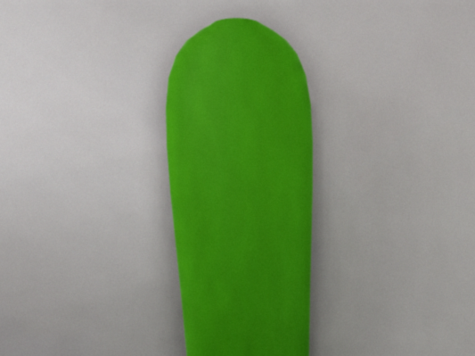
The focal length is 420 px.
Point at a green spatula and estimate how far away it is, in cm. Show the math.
Position in the image: (225, 295)
Edge pixels: (170, 187), (312, 187)
Apparent span = 312 - 170 = 142 px
True span ≈ 2.6 cm
Distance = focal length * true span / apparent span = 420 * 2.6 / 142 = 7.7 cm
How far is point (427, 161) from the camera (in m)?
0.097
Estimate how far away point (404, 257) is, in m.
0.095
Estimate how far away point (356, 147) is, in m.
0.096
